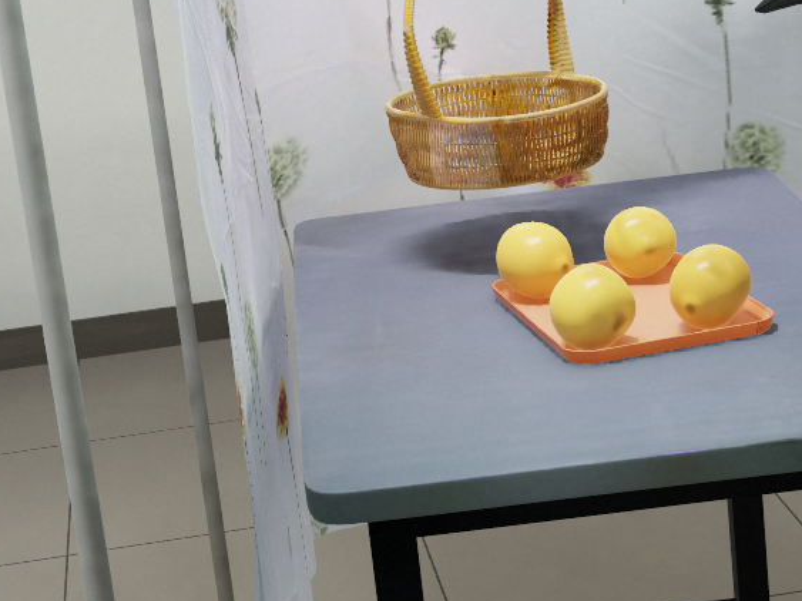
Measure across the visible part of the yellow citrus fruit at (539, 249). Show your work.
Real size ≈ 7.7 cm
Opposite edges: (509, 287), (556, 229)
Apparent size = √((556 - 509)² + (287 - 229)²) = 75 px
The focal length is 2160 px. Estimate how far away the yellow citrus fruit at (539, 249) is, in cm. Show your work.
Depth = focal length · real size / apparent size = 2160 · 7.7 / 75 = 221.8 cm
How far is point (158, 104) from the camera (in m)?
2.773
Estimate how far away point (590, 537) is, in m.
3.551
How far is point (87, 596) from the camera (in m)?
1.675
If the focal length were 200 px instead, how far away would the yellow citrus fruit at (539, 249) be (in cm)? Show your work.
Depth = focal length · real size / apparent size = 200 · 7.7 / 75 = 20.5 cm
